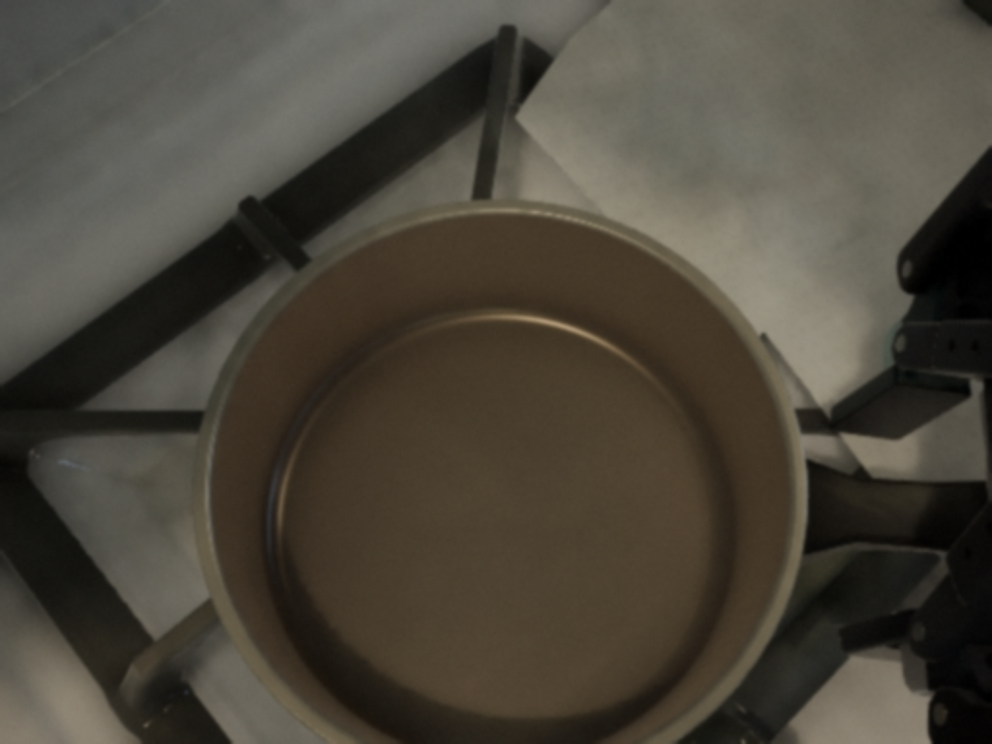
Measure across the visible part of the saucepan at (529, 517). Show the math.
Real size ≈ 15.9 cm
Endpoints: (255, 315), (745, 677)
Apparent size = √((745 − 255)² + (677 − 315)²) = 609 px
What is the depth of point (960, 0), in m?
0.453
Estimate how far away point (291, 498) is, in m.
0.343
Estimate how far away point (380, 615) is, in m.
0.330
